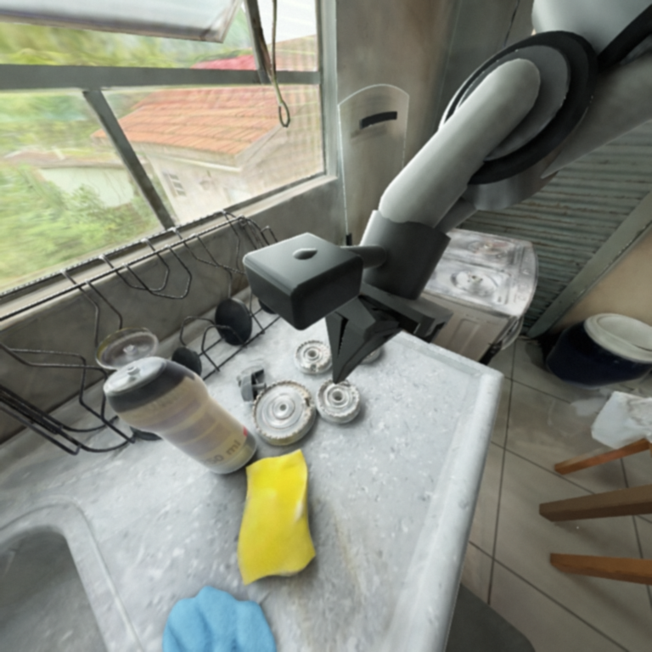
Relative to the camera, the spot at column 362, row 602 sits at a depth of 0.211 metres.
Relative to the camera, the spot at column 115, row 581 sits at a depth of 0.229 metres.
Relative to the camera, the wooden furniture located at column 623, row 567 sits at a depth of 0.606 metres.
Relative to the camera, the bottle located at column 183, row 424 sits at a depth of 0.190 metres.
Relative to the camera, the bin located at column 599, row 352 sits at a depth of 1.090 metres.
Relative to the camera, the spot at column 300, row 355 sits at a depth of 0.401 metres.
